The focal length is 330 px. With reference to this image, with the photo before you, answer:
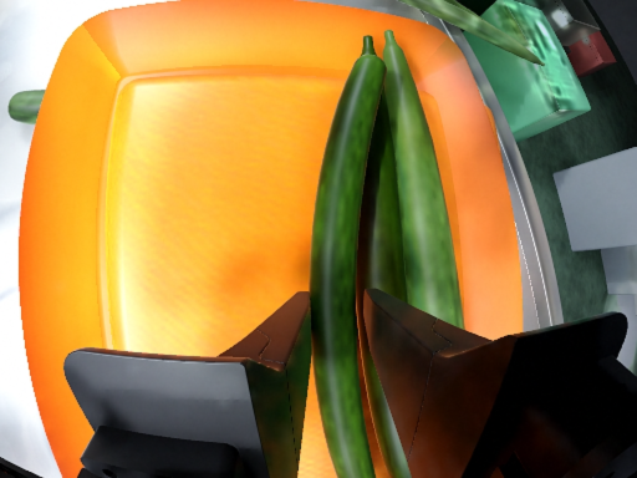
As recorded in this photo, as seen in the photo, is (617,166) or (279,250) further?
(617,166)

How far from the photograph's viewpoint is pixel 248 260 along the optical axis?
0.419ft

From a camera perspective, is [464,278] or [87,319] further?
[464,278]

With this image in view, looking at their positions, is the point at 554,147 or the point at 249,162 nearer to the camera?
the point at 249,162

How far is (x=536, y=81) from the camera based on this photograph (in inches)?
35.58

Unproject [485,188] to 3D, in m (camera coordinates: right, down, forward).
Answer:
(0.084, -0.025, 0.148)

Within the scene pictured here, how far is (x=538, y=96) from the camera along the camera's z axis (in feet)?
3.034

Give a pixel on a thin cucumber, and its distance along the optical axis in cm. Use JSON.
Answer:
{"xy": [325, 244], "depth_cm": 10.3}

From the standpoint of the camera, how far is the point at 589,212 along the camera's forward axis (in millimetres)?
1254

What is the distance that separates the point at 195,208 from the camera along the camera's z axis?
0.410 ft

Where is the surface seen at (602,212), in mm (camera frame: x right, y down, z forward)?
(1393, -131, 1173)

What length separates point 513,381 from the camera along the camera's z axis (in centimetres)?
3.7

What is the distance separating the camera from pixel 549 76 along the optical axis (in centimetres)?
86.4

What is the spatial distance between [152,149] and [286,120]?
6.0 centimetres

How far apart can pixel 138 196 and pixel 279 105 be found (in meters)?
0.073

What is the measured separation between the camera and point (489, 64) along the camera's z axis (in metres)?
1.075

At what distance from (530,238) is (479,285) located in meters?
0.211

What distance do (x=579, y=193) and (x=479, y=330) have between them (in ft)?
5.632
